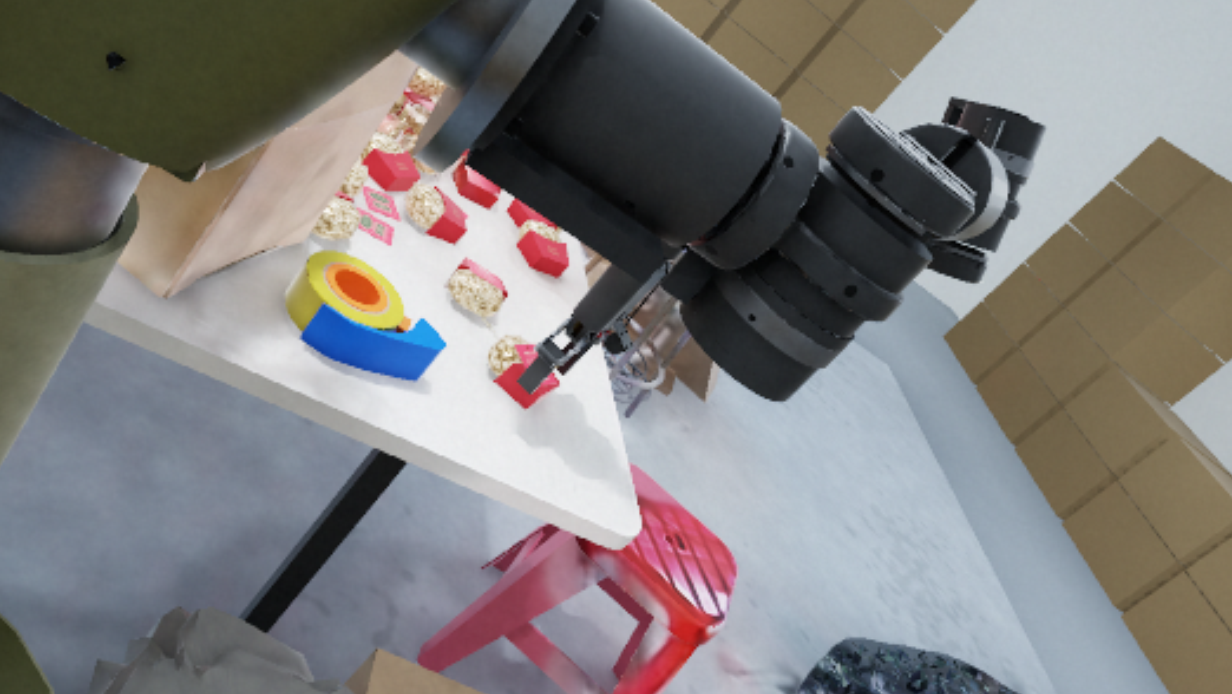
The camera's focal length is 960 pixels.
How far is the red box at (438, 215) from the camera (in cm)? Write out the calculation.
Real size ≈ 9.6 cm
Opposite edges: (410, 187), (461, 238)
Size in the image = sqrt((461 - 410)^2 + (238 - 187)^2) = 72 px
Distance from the camera = focal length * real size / size in the image = 960 * 9.6 / 72 = 128.0 cm
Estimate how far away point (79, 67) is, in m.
0.385
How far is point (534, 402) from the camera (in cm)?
112.9
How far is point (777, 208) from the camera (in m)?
0.476
